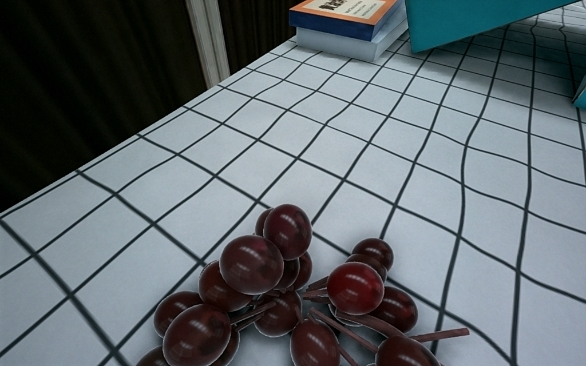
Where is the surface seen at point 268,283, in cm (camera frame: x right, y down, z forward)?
(-0.8, 3.3, 8.2)

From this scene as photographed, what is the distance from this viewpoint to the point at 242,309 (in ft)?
0.393

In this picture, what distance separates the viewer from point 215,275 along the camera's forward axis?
0.092 m

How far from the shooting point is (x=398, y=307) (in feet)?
0.343

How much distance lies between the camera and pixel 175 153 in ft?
0.622

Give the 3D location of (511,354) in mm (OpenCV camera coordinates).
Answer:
(95, 75, 110)

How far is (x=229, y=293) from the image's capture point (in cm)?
9.0

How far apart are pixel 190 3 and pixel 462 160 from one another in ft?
1.120

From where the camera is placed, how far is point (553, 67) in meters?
0.301

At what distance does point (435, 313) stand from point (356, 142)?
0.124 meters

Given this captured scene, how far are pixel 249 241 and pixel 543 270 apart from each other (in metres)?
0.159

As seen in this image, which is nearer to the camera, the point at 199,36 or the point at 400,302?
the point at 400,302

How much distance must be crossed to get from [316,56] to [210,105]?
154 mm

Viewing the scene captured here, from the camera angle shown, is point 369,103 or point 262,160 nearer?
point 262,160

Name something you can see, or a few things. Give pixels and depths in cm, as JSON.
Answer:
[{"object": "pale flat package", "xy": [351, 46], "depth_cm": 29.9}]

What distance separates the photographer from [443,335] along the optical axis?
0.102 metres

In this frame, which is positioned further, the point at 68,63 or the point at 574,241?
the point at 68,63

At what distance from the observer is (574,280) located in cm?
13.2
